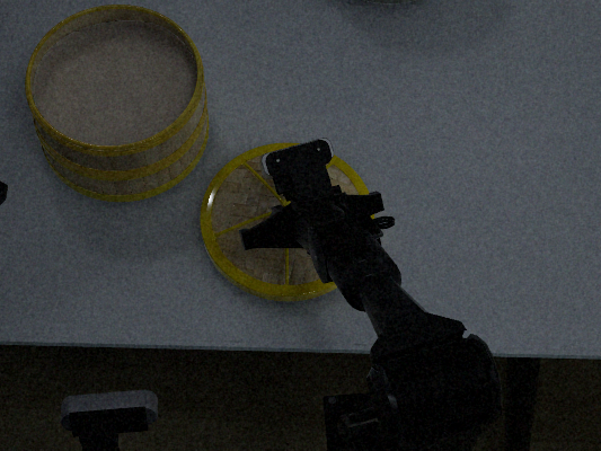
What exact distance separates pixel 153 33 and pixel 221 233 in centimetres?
27.3

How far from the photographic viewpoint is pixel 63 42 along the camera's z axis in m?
1.509

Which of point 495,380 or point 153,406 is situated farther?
point 153,406

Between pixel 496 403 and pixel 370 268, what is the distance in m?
0.191

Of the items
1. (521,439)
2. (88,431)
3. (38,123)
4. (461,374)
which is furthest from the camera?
(521,439)

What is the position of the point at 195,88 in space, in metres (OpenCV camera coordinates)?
(-0.125, -0.163, 1.440)

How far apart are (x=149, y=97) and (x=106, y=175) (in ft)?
0.367

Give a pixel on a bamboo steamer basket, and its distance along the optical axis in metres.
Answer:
(140,153), 1.420 metres

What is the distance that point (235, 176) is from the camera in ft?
4.930

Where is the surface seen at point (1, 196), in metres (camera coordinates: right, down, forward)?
(-0.298, -0.029, 1.208)

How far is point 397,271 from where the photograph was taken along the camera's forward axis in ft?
3.638

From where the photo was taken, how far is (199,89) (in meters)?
1.442

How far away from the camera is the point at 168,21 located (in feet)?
4.878

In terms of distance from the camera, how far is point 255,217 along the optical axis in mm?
1463

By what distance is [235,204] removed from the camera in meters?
1.478

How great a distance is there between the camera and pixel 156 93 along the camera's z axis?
1.484 m

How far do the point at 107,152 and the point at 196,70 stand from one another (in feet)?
0.527

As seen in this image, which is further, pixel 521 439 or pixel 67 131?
pixel 521 439
